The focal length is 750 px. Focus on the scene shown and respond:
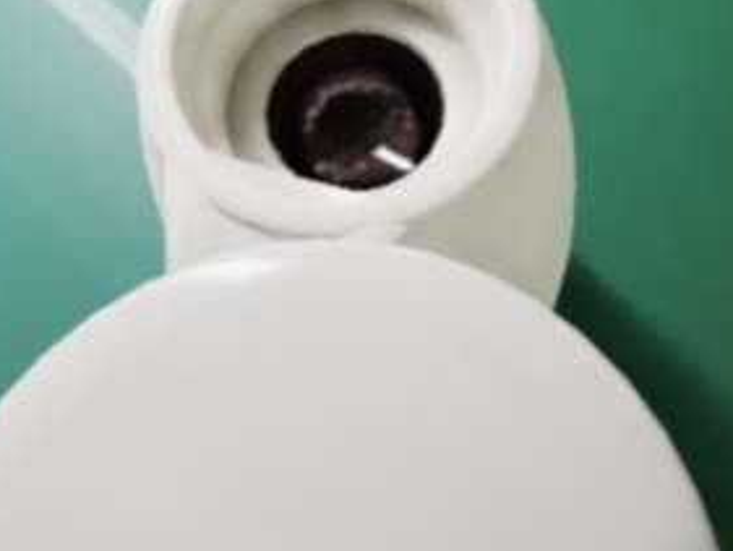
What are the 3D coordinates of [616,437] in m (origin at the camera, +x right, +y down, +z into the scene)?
(0.026, 0.017, 0.077)

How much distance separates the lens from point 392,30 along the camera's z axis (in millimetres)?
198

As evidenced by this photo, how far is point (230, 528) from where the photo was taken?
0.252 ft

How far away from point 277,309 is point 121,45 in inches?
14.89

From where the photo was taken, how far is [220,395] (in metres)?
0.08

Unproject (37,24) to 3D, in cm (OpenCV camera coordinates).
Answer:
(-18.0, -14.0, 42.5)

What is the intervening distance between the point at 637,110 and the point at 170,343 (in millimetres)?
347

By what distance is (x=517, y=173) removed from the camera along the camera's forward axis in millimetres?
162

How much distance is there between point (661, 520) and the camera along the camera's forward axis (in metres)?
0.07

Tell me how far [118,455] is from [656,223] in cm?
32.8

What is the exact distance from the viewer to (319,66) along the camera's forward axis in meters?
0.21

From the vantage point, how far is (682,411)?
0.33 m

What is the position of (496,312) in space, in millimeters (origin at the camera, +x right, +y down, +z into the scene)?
(15, 4, 81)

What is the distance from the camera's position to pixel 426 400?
0.258 feet

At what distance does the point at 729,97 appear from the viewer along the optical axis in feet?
1.22

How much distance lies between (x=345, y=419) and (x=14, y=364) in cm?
33.8
